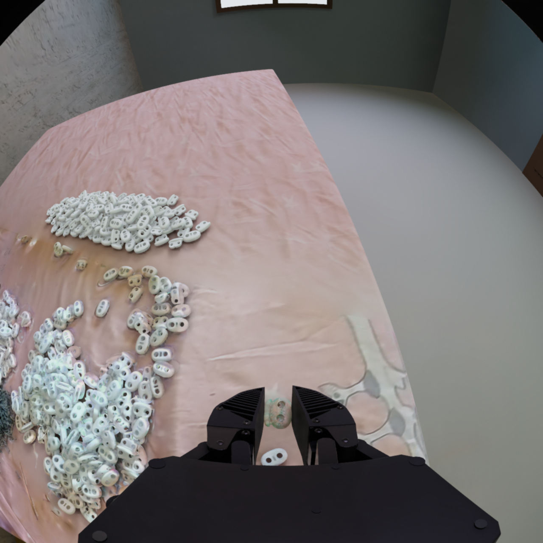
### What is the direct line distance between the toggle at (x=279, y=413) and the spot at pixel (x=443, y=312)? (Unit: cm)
I get 112.6 cm.

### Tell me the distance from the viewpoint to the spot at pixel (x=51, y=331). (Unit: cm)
Maybe 25.3 cm.

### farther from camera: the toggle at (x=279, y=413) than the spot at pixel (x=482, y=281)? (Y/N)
N

